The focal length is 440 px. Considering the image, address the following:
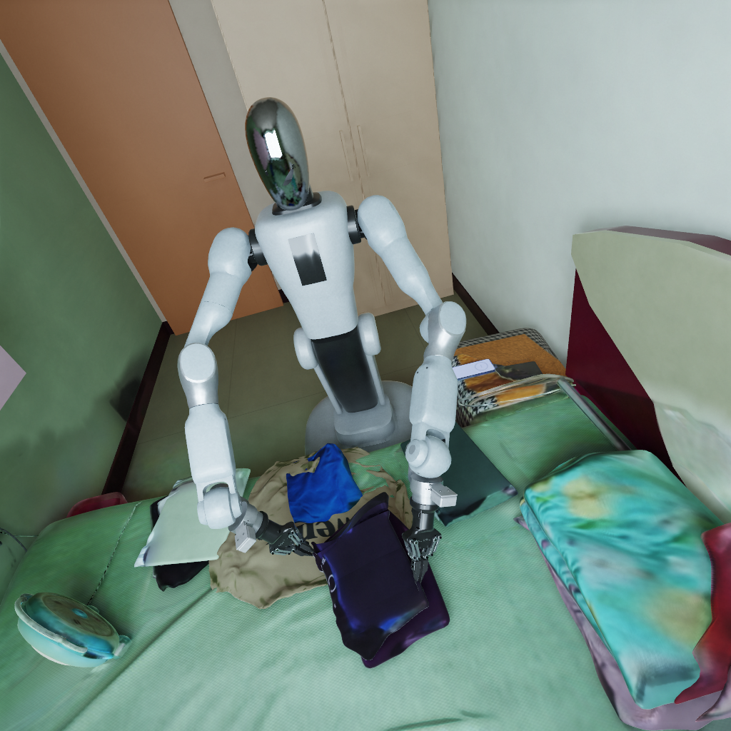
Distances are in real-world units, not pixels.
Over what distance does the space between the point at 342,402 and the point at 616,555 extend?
990mm

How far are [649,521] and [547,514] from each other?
0.210 metres

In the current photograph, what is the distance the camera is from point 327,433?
1844 millimetres

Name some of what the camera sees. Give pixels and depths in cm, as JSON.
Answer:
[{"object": "folded turquoise quilt", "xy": [607, 531], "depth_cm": 98.8}, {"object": "pale grey curved tube", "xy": [550, 375], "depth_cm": 152.8}]

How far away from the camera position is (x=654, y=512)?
3.164ft

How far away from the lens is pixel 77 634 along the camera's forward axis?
1.012 meters

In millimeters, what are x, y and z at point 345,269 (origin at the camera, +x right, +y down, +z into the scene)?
(-57, -267, 1214)

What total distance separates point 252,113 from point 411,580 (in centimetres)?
113.4

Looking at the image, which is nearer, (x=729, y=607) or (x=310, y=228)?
(x=729, y=607)

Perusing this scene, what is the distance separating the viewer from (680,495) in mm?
976

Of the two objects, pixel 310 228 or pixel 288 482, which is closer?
pixel 310 228

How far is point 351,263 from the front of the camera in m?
1.237

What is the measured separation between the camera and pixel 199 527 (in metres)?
1.348

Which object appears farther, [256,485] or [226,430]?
[256,485]

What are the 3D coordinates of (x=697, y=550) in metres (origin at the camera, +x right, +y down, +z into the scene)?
(0.664, 0.369, 0.872)

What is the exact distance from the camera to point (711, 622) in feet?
2.598

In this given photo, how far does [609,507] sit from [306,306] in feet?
3.006

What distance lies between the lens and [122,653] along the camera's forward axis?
112.7 centimetres
